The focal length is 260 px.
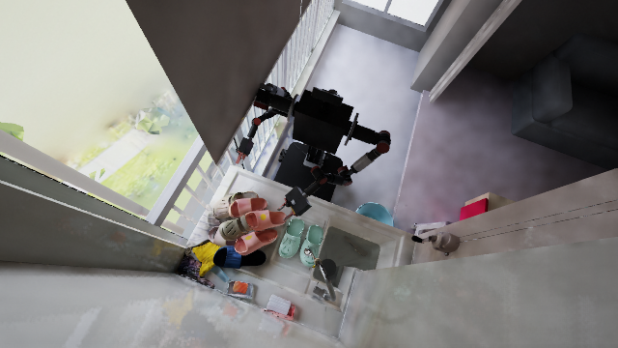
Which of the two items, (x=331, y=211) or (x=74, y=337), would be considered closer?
(x=74, y=337)

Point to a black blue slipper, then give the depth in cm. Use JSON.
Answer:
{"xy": [255, 258], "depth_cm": 143.2}

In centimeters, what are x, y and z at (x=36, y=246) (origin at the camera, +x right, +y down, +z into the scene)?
(-60.1, 16.1, 57.0)

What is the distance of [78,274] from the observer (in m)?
0.64

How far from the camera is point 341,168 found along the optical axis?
5.358 feet

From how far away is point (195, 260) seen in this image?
1.37 m

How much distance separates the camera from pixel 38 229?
560 millimetres

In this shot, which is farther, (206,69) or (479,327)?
(206,69)

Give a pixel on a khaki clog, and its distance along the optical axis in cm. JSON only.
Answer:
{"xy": [227, 229], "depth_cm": 134.4}

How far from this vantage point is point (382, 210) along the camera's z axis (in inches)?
98.18

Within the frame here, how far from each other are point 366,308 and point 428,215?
1841 mm

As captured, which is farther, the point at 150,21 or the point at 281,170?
the point at 281,170

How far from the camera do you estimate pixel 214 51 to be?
0.97 meters

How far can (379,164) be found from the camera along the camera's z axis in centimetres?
288.7

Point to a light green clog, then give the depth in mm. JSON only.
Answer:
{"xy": [293, 239], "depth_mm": 1455}

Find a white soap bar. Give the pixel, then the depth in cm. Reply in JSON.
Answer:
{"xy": [278, 304], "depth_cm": 131.9}

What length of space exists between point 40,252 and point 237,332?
0.49 metres

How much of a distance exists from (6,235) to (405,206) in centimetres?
268.2

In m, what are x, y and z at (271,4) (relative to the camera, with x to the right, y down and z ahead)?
(-0.187, -0.854, 1.303)

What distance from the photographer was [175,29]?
73.6 centimetres

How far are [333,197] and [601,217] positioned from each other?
2100 millimetres

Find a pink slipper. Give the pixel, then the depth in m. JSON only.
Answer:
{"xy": [265, 222], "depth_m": 1.418}
